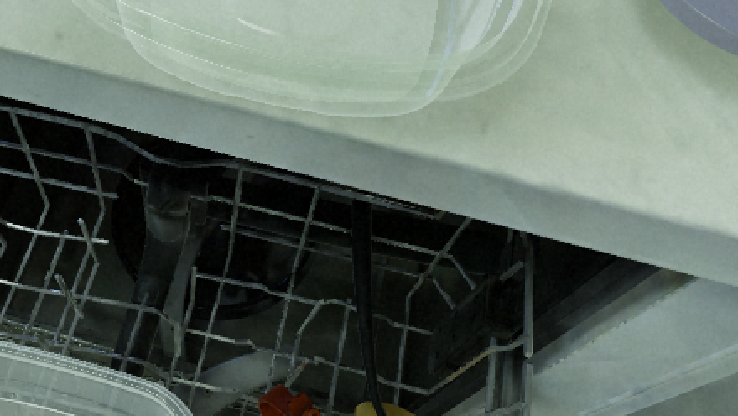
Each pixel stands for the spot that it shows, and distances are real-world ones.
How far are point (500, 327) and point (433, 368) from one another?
114mm

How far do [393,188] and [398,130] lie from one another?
0.104 feet

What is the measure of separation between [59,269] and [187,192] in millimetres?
520

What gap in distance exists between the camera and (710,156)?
31.1 centimetres

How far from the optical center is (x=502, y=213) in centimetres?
31.4

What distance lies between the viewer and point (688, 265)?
0.324m

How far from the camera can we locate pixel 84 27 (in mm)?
279

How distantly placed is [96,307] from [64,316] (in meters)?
0.421

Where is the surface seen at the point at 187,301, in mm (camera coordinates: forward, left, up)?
(1018, 247, -123)

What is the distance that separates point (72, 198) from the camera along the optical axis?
1.049 metres

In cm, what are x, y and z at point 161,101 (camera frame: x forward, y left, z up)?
(28.2, 8.0, 4.1)

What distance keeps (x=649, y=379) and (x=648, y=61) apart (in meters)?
0.304

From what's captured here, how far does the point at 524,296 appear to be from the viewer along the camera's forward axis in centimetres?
52.4

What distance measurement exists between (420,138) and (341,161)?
0.108 feet

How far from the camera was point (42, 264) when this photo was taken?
1.003 m

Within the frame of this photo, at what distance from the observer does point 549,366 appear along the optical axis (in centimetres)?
58.4

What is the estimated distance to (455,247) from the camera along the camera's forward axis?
2.190 ft

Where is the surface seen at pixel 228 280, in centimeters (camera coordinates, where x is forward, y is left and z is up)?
(64.8, 12.1, -6.1)
